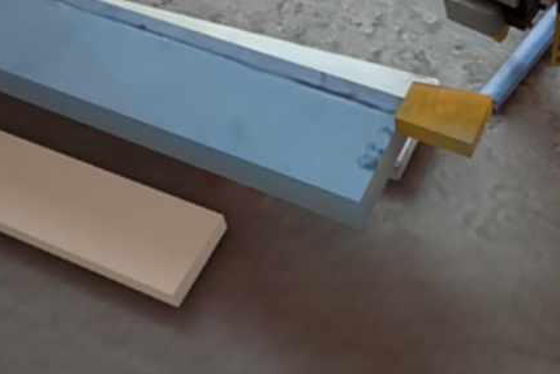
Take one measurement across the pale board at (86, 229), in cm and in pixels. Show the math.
True span ~ 6.6 cm
Edges: (74, 263), (108, 172)
Span in pixels = sqrt((108 - 74)**2 + (263 - 172)**2) = 97 px
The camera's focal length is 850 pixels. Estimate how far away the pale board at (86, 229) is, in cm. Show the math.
Distance from the camera = focal length * true span / span in pixels = 850 * 6.6 / 97 = 57.8 cm
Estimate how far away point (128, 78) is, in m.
0.560
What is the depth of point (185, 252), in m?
0.541
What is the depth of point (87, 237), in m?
0.551
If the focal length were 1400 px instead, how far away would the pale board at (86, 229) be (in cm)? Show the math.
Distance from the camera = focal length * true span / span in pixels = 1400 * 6.6 / 97 = 95.3 cm
